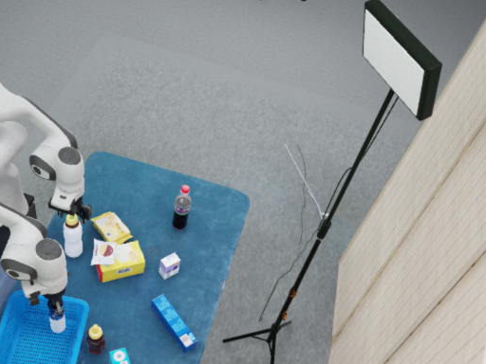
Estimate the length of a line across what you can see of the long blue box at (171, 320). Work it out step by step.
Actual span ≈ 21.8 cm
Endpoints: (155, 297), (192, 348)
Apparent span = sqrt((192 - 155)^2 + (348 - 297)^2) = 63 px
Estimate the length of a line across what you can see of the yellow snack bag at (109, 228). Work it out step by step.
Actual span ≈ 9.4 cm
Endpoints: (101, 235), (120, 220)
Apparent span = sqrt((120 - 101)^2 + (235 - 220)^2) = 24 px
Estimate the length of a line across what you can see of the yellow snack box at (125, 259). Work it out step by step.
Actual span ≈ 17.5 cm
Endpoints: (95, 267), (143, 255)
Apparent span = sqrt((143 - 95)^2 + (267 - 255)^2) = 49 px
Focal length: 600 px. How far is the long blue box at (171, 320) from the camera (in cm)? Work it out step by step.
Distance from the camera = focal length * actual span / apparent span = 600 * 21.8 / 63 = 207.6 cm
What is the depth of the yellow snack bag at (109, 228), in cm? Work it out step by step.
Distance from the camera = focal length * actual span / apparent span = 600 * 9.4 / 24 = 235.0 cm
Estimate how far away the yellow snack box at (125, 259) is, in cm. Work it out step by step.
Distance from the camera = focal length * actual span / apparent span = 600 * 17.5 / 49 = 214.3 cm
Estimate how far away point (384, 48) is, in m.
1.531
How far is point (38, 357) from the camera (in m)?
1.989
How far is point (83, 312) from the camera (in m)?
2.017
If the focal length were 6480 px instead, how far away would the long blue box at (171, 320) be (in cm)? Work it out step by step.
Distance from the camera = focal length * actual span / apparent span = 6480 * 21.8 / 63 = 2242.3 cm
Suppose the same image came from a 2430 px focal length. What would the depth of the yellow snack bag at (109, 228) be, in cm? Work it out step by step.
Distance from the camera = focal length * actual span / apparent span = 2430 * 9.4 / 24 = 951.8 cm
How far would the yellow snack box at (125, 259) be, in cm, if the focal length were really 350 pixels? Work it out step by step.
Distance from the camera = focal length * actual span / apparent span = 350 * 17.5 / 49 = 125.0 cm
